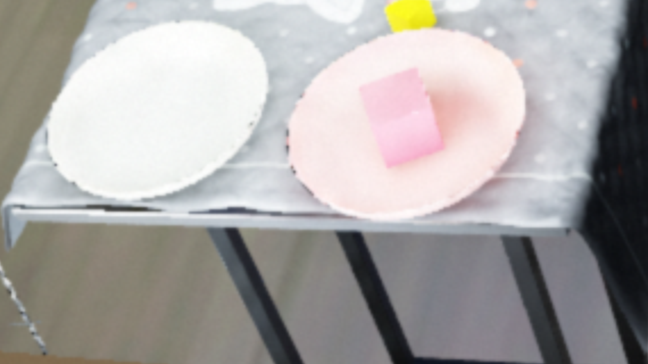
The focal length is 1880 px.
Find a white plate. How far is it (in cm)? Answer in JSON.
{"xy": [155, 94], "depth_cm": 165.2}
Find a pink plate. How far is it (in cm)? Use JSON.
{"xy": [328, 153], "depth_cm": 154.3}
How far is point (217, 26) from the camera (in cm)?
166.0
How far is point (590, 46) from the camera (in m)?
1.553
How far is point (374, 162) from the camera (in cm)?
152.3
